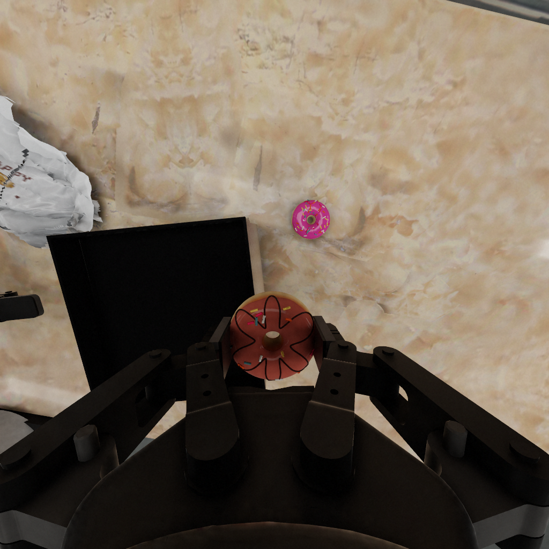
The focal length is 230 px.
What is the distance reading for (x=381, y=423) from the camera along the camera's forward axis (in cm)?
41.5

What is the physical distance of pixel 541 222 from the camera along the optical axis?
13.63 inches

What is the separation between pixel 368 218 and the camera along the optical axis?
0.343 m

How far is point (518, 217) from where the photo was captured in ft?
1.130

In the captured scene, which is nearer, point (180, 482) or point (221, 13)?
point (180, 482)

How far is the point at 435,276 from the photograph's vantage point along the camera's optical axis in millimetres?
362

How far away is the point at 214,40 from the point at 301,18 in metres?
0.114

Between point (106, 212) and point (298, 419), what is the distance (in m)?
0.395

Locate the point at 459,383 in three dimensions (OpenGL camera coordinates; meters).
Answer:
(0.320, -0.188, -0.399)

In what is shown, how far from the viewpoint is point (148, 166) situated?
0.327 meters

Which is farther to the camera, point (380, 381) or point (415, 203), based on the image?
point (415, 203)

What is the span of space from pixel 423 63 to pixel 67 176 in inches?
19.77

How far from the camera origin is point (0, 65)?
11.87 inches

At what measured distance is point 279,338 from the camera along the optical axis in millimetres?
146

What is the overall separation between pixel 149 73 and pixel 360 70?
28.0 cm

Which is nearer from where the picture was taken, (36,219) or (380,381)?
(380,381)

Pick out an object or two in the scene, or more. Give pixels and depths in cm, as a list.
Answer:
- pink mini donut [308, 207]: 31.7 cm
- orange mini donut [265, 319]: 13.0 cm

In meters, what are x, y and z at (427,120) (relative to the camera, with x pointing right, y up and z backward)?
(0.211, 0.213, -0.318)
